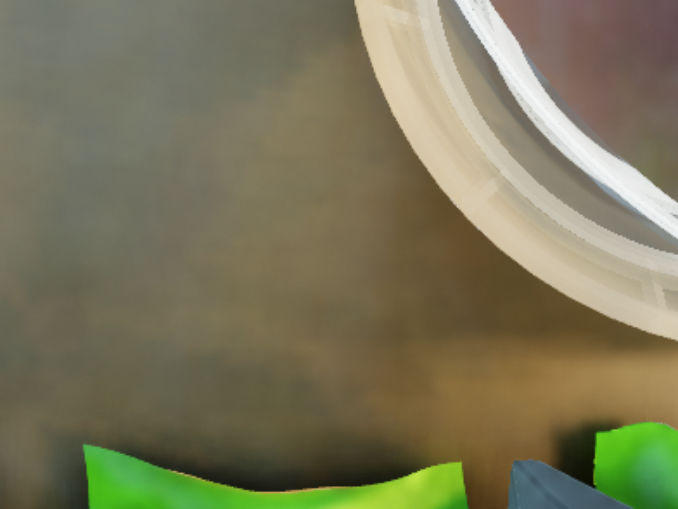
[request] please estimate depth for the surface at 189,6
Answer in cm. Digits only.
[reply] 13.5
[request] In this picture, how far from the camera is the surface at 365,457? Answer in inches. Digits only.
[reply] 5.2
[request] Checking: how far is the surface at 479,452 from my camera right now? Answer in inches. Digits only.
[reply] 5.2
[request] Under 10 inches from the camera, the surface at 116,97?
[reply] Yes
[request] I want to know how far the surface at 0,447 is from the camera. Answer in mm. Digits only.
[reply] 131
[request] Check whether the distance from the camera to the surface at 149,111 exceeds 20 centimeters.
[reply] No
